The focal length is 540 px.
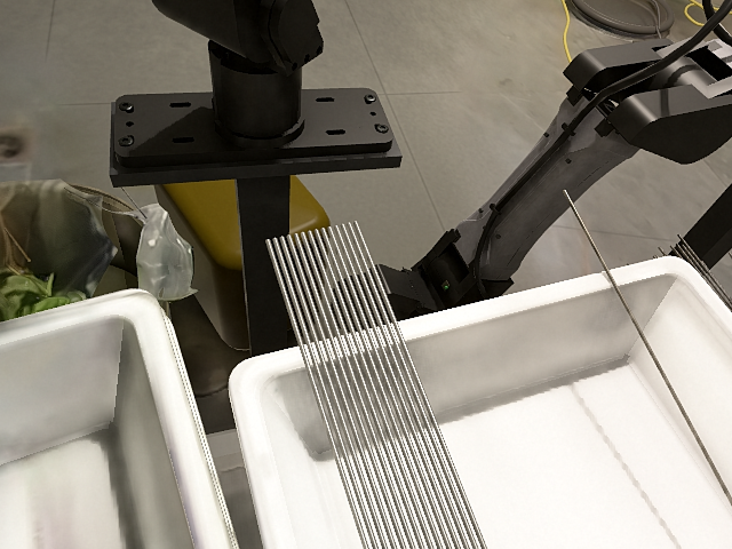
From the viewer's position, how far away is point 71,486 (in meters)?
0.245

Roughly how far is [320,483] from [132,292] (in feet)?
0.422

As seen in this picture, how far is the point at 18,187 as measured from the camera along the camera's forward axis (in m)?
0.656

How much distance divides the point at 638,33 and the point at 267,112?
1813mm

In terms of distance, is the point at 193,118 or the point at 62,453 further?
the point at 193,118

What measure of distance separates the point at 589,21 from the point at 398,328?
193.8 cm

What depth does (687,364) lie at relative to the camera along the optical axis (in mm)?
310

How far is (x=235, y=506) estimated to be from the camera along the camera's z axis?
0.874 ft

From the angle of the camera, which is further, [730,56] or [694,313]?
[730,56]

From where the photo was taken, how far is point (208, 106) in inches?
16.31

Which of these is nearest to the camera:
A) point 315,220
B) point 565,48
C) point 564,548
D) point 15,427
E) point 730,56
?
point 15,427

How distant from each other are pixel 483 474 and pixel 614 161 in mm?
295

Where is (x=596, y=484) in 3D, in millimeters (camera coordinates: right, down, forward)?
(125, 113, 290)

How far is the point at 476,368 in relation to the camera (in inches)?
11.56

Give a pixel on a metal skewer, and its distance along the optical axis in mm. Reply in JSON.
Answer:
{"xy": [337, 293], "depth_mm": 265}

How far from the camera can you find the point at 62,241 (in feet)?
2.311

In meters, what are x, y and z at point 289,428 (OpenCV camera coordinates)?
(-0.036, 0.073, 0.259)

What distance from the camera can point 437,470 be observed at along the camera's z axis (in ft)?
0.771
